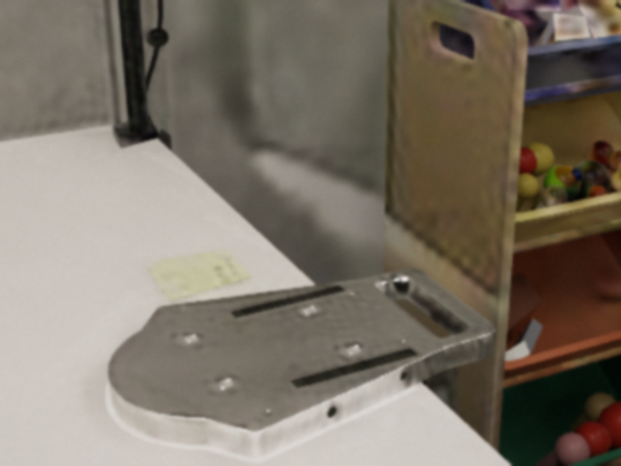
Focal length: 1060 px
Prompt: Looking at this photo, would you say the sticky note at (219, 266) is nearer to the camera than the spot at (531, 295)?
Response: yes

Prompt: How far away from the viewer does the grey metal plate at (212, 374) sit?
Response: That's 0.73m.

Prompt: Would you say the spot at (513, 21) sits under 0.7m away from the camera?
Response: no

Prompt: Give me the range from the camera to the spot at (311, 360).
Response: The depth is 0.75m.

